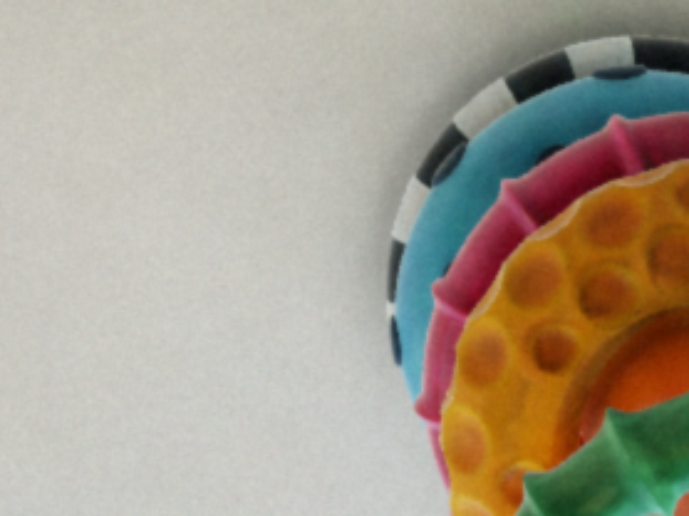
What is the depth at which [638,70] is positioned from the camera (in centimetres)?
32.6

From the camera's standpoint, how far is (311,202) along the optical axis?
37.8cm

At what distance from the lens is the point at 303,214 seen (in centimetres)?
37.8

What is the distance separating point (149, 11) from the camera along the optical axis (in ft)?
1.217

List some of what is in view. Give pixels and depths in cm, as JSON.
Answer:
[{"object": "orange ring", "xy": [633, 224], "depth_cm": 25.2}]

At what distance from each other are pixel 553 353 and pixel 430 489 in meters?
0.141

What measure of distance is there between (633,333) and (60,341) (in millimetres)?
169

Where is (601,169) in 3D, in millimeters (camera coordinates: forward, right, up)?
(274, 41, 14)

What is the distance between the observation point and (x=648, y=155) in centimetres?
27.3

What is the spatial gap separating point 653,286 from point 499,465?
1.41 inches

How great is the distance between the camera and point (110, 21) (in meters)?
0.372

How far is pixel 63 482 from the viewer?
1.290 ft

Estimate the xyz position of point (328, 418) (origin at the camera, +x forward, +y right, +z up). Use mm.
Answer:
(387, -4, -37)

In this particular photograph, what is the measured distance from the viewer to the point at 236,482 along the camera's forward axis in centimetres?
39.1
